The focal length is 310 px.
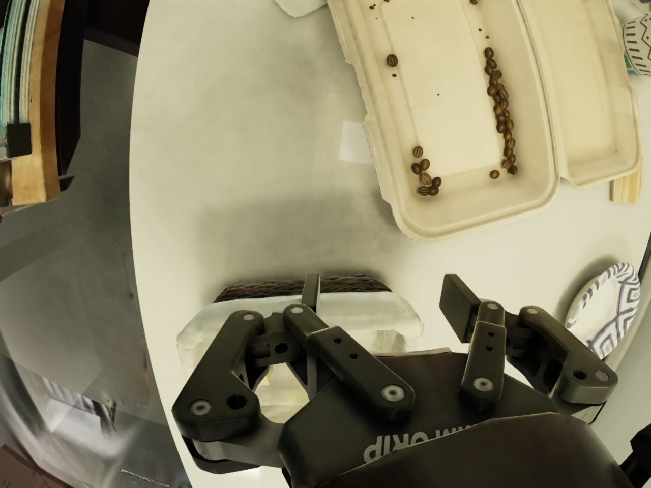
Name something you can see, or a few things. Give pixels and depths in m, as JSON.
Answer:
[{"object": "patterned bowl", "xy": [607, 302], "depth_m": 0.298}]

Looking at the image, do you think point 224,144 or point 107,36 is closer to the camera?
point 224,144

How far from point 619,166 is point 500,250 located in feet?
0.58

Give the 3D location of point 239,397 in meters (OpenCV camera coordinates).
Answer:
(-0.023, 0.042, 0.075)

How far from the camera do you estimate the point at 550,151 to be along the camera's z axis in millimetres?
206

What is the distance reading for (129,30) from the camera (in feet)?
1.22

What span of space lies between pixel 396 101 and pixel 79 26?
41.9 cm

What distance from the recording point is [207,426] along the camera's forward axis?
64 mm

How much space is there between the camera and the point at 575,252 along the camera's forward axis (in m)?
0.28

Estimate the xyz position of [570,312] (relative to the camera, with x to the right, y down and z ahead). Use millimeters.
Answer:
(296, 83, 288)

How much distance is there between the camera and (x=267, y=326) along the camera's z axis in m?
0.12

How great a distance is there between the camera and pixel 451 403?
0.240 ft

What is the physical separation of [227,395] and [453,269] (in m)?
0.26

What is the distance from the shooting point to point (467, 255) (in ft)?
0.91

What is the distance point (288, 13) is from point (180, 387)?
424 mm

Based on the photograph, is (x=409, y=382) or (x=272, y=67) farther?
(x=272, y=67)

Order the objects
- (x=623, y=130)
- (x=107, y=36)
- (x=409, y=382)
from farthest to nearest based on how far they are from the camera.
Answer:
(x=107, y=36), (x=623, y=130), (x=409, y=382)

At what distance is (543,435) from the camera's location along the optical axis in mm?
33
